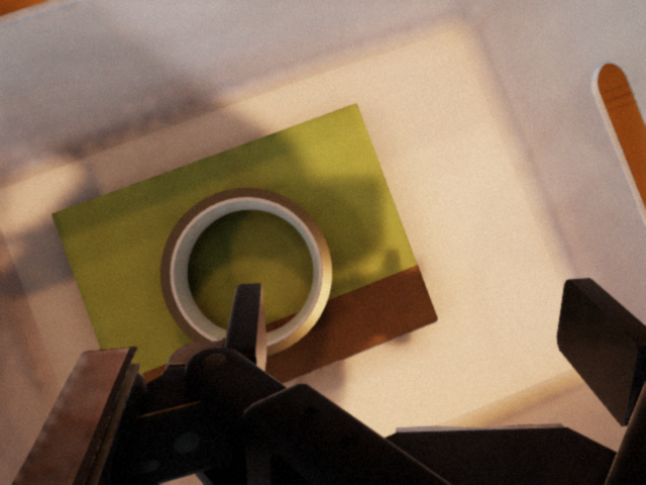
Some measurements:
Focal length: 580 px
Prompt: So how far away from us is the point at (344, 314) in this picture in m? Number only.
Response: 0.355

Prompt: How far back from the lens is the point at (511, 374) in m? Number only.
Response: 0.400

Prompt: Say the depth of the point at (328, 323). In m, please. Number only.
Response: 0.354

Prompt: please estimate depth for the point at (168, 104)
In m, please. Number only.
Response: 0.374

